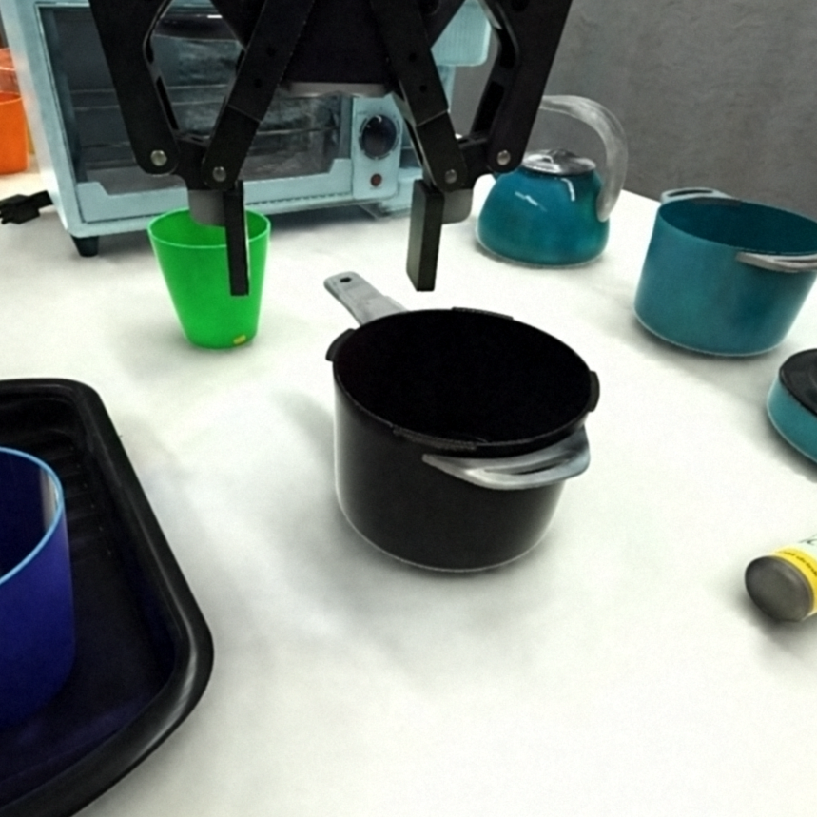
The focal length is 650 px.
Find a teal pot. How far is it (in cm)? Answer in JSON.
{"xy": [743, 288], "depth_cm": 42.2}
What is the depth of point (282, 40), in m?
0.184
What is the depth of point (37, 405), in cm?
35.8
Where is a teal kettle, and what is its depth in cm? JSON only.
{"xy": [559, 226], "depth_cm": 56.1}
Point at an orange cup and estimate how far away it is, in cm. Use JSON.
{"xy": [3, 130], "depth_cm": 72.8}
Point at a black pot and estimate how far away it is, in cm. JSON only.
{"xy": [412, 453], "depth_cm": 24.9}
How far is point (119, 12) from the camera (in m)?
0.179
